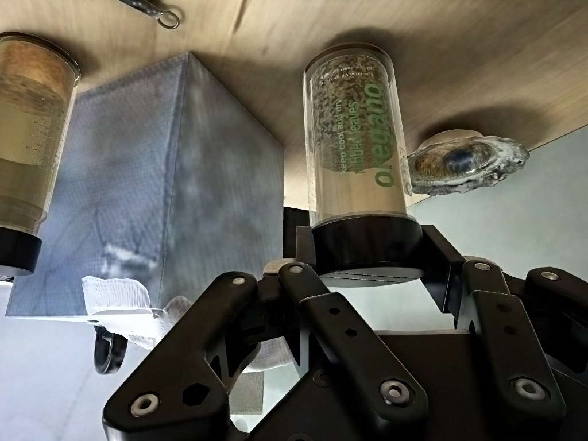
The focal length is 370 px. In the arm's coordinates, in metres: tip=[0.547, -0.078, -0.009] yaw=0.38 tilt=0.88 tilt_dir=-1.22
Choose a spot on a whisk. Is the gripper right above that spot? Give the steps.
Whisk: pixel (152, 10)
Where the gripper would land: (358, 158)
Offset right in the image ≈ -0.094 m
Offset up in the image ≈ 0.039 m
Image right, in the arm's axes = (cos(yaw), sin(yaw)) = (cos(0.38), sin(0.38)) = (0.929, 0.371)
Image up, in the arm's axes = (-sin(yaw), cos(yaw)) = (-0.371, 0.929)
Move = offset right × image right + offset up × image up = -0.094 × (0.929, 0.371) + 0.039 × (-0.371, 0.929) = (-0.102, 0.001) m
Goal = tip + move = (0.547, -0.078) + (-0.102, 0.001) = (0.445, -0.077) m
Distance to move = √((-0.102)² + 0.001²) = 0.102 m
Lined up (within 0.02 m)? 0.102 ≥ 0.02, so no
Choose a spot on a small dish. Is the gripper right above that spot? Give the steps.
Small dish: pixel (470, 157)
Where the gripper would land: (358, 158)
Offset right in the image ≈ 0.102 m
Offset up in the image ≈ -0.088 m
Image right, in the arm's axes = (cos(yaw), sin(yaw)) = (cos(0.38), sin(0.38)) = (0.929, 0.371)
Image up, in the arm's axes = (-sin(yaw), cos(yaw)) = (-0.371, 0.929)
Move = offset right × image right + offset up × image up = 0.102 × (0.929, 0.371) + (-0.088) × (-0.371, 0.929) = (0.127, -0.044) m
Goal = tip + move = (0.547, -0.078) + (0.127, -0.044) = (0.674, -0.122) m
Distance to move = √(0.127² + (-0.044)²) = 0.134 m
Lined up (within 0.02 m)? 0.134 ≥ 0.02, so no
